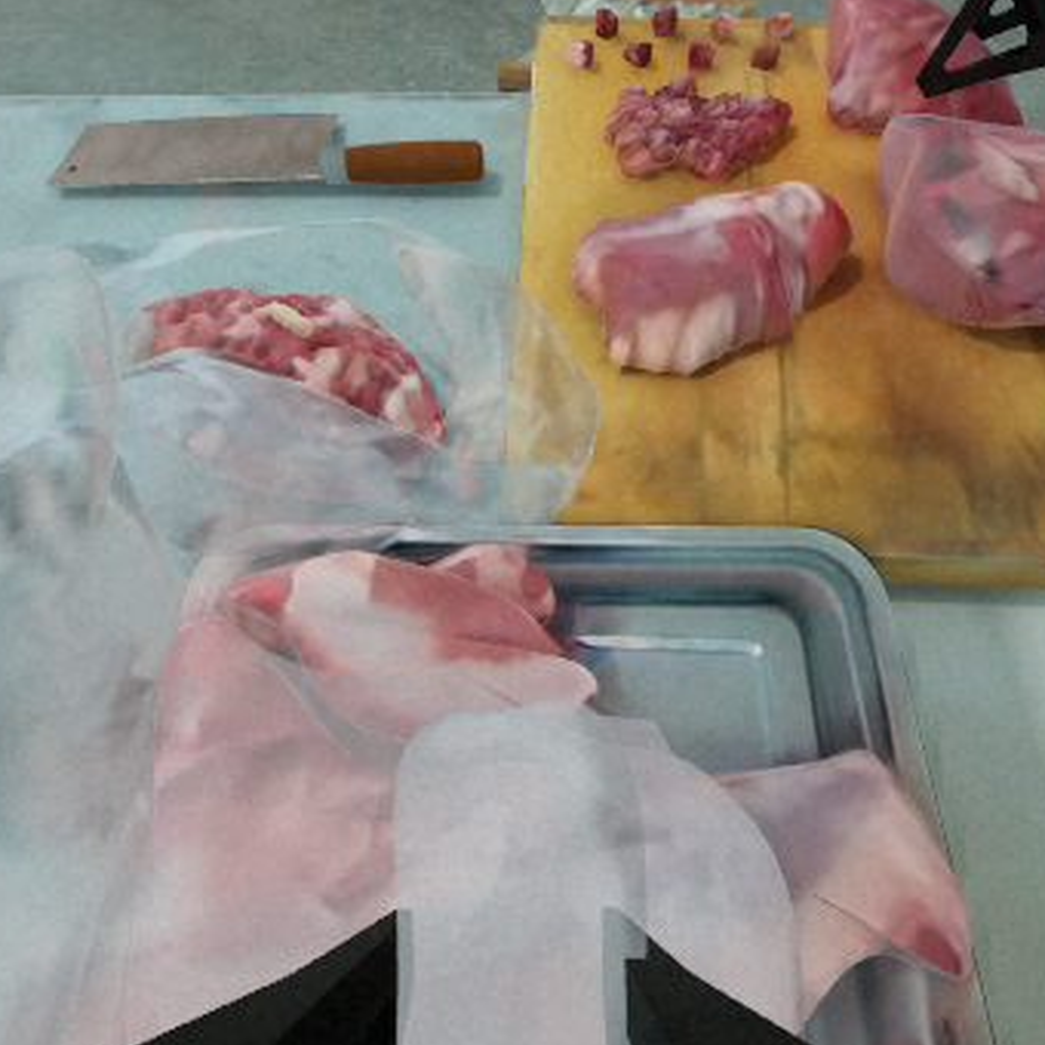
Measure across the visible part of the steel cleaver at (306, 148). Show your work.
Actual size ≈ 30.6 cm
Endpoints: (68, 151), (482, 147)
Size in pixels = √((482 − 68)² + (151 − 147)²) = 414 px
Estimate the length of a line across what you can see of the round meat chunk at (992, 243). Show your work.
Actual size ≈ 11.6 cm
Endpoints: (981, 325), (1008, 126)
Size in pixels = √((1008 − 981)² + (325 − 126)²) = 201 px
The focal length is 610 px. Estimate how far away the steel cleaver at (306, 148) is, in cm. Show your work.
Distance = focal length × actual size ÷ size in pixels = 610 × 30.6 ÷ 414 = 45.1 cm
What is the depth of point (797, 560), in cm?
28.3
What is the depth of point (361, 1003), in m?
0.079
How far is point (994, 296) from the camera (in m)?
0.321
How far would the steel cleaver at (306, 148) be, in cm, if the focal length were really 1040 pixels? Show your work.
Distance = focal length × actual size ÷ size in pixels = 1040 × 30.6 ÷ 414 = 76.9 cm
